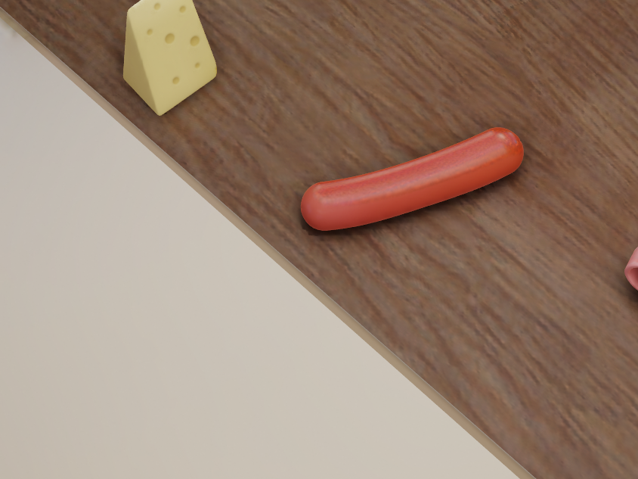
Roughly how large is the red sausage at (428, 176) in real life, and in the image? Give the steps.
True span: about 11.6 cm
Endpoints: (302, 216), (522, 147)
Span in the image = sqrt((522 - 302)^2 + (216 - 147)^2) = 231 px
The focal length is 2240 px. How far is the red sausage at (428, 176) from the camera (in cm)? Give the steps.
Depth = focal length * true span / span in the image = 2240 * 11.6 / 231 = 112.5 cm
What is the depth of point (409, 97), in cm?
117.2
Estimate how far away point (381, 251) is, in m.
1.125
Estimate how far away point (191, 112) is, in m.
1.179
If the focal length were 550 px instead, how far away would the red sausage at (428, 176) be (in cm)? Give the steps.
Depth = focal length * true span / span in the image = 550 * 11.6 / 231 = 27.6 cm
